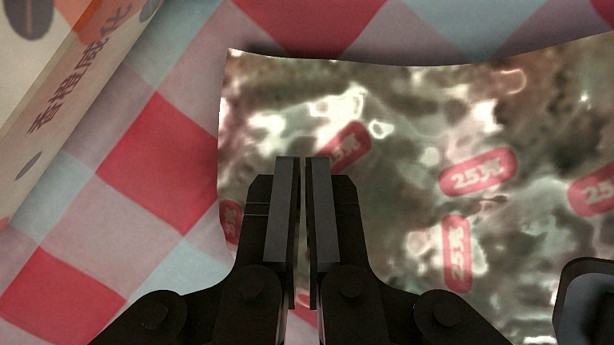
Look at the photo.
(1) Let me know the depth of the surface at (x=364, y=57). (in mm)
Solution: 140
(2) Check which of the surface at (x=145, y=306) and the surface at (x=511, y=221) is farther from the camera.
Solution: surface at (x=511, y=221)
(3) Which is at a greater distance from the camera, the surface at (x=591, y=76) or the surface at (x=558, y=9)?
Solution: surface at (x=558, y=9)
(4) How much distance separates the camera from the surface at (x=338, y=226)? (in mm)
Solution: 101
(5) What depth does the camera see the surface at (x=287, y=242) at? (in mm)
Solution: 92
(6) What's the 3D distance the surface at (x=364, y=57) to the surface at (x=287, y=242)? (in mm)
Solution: 77
